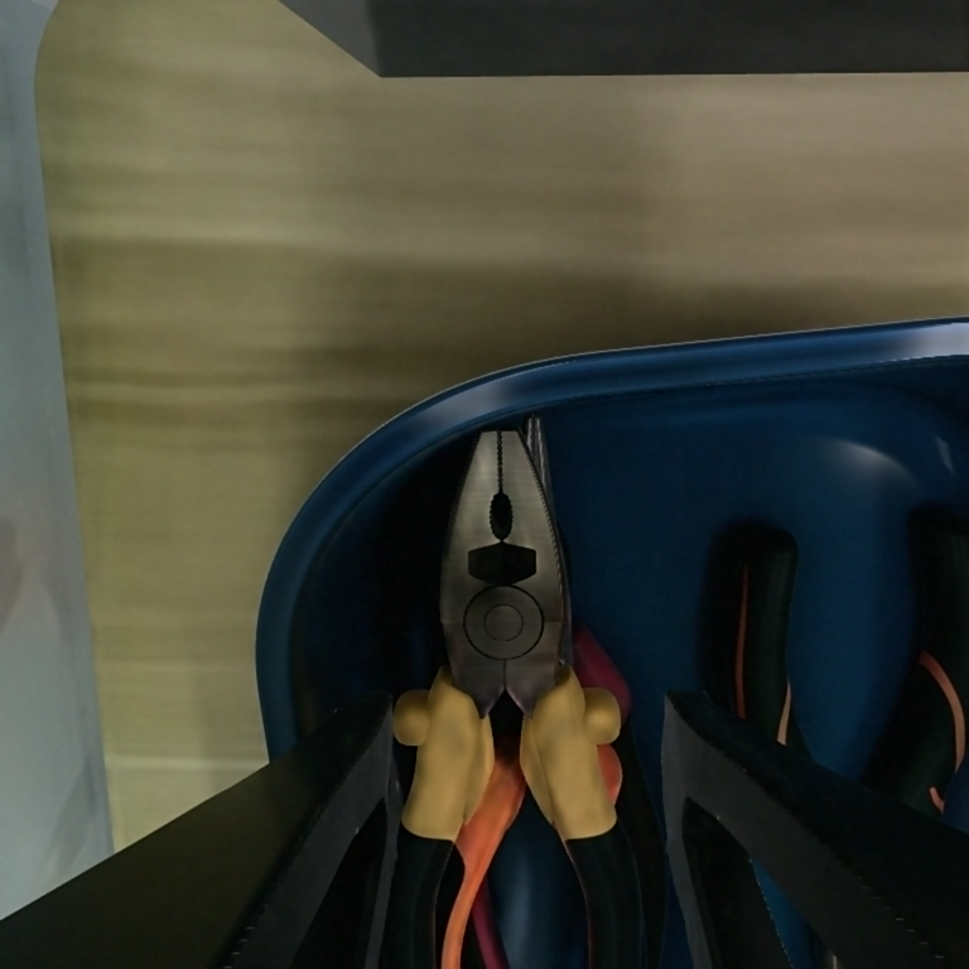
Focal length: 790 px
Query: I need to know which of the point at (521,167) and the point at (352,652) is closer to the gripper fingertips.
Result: The point at (352,652).
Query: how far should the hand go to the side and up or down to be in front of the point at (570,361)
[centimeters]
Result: Right 0.7 centimetres, up 4.5 centimetres.
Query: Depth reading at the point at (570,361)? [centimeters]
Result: 11.2 centimetres.
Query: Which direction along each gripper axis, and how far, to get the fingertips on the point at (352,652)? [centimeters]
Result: Left 3.2 centimetres, down 1.8 centimetres, forward 5.0 centimetres.
